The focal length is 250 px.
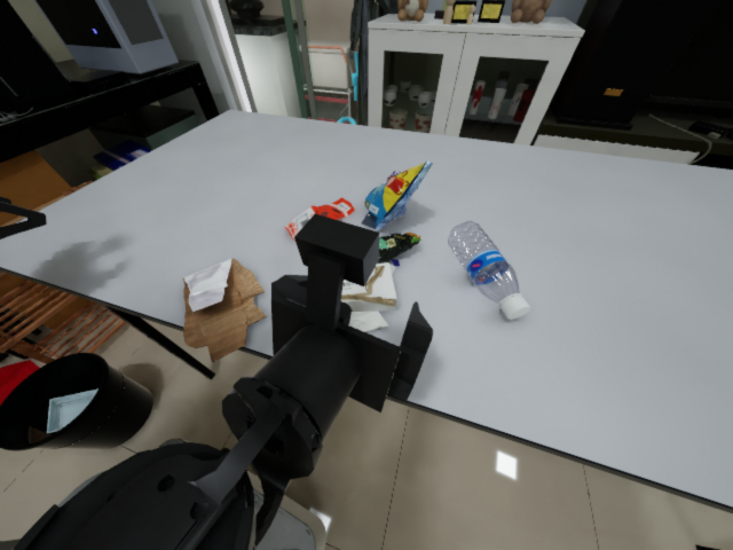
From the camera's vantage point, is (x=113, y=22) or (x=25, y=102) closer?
(x=25, y=102)

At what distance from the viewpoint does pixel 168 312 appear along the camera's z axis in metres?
0.37

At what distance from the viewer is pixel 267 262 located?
1.421ft

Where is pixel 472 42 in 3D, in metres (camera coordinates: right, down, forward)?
(0.406, -0.889, 0.973)

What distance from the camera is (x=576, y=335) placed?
1.136ft

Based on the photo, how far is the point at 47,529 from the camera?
0.08 m

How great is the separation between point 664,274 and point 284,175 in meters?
0.76

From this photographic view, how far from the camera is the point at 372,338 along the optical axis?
0.17 m

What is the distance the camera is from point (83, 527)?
0.08 m

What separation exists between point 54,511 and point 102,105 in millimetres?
1737

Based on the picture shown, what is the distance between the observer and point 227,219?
509 millimetres

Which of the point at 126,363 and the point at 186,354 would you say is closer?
the point at 186,354

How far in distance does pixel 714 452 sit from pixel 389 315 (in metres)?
0.36

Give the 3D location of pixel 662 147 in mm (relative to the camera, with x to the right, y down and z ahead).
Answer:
(1223, -527, 1048)

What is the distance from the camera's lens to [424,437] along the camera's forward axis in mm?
916

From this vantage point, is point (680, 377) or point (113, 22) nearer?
point (680, 377)

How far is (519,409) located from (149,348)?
143.1 cm
